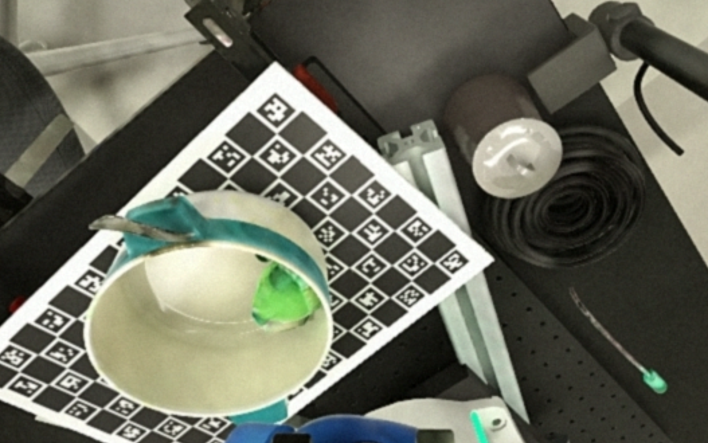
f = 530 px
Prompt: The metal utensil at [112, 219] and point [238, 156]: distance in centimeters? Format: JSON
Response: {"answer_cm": 9}

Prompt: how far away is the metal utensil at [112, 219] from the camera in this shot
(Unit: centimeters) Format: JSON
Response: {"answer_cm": 23}

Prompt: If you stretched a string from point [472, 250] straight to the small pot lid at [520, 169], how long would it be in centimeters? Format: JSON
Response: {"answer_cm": 8}

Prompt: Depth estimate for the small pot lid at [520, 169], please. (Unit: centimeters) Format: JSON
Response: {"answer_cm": 30}

